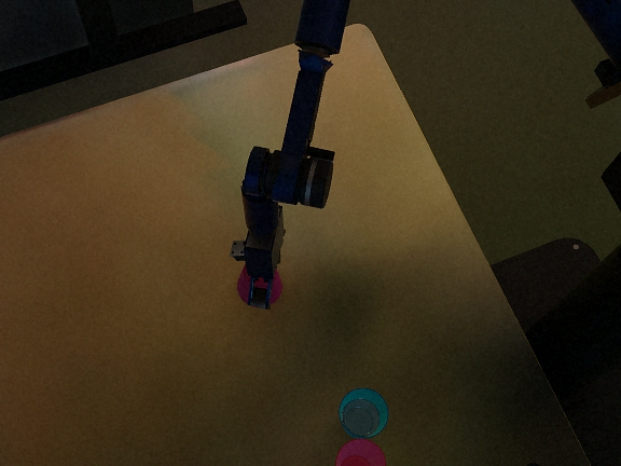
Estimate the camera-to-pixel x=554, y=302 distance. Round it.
Maybe 6 feet.
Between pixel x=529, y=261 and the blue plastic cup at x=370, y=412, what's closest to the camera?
Should be the blue plastic cup at x=370, y=412.
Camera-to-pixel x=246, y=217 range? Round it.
Somewhere near 4 feet.
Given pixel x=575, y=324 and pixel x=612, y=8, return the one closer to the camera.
Pixel x=612, y=8, I think.
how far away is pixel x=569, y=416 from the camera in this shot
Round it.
Around 6 feet.
